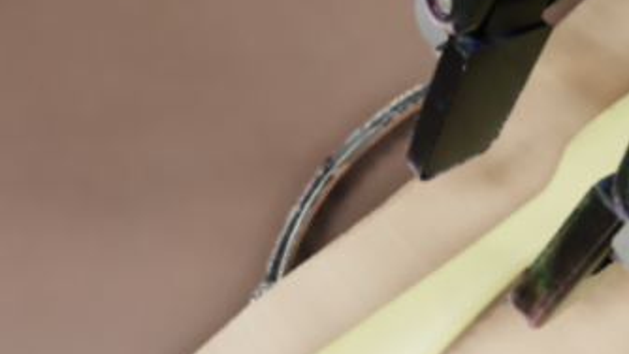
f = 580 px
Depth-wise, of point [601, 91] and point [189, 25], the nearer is point [601, 91].
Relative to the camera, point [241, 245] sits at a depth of 7 inches.
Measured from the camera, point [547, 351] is 5 inches away.
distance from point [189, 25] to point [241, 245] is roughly 3 inches
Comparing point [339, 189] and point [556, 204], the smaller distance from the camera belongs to point [556, 204].
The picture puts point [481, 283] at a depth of 5 inches.
